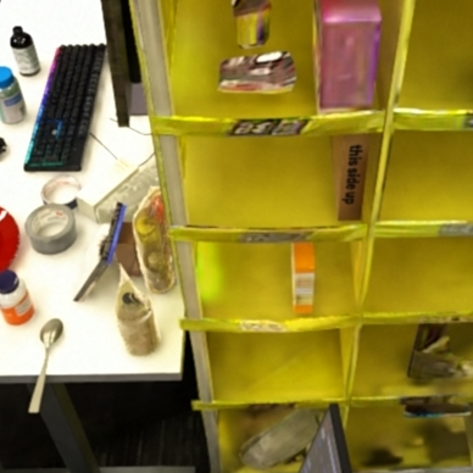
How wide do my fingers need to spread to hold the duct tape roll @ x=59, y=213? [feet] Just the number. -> 0.3
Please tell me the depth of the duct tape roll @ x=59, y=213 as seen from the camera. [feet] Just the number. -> 5.8
